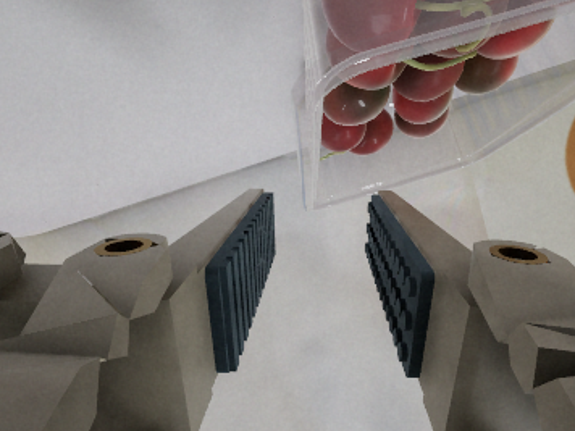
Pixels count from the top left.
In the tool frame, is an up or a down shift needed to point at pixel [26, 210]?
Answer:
Down.
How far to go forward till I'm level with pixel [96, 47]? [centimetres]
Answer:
3.0 centimetres.
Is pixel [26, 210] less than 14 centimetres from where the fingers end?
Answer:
Nope.
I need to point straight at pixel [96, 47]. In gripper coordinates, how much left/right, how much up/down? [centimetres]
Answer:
7.2 centimetres to the left / 5.0 centimetres up.
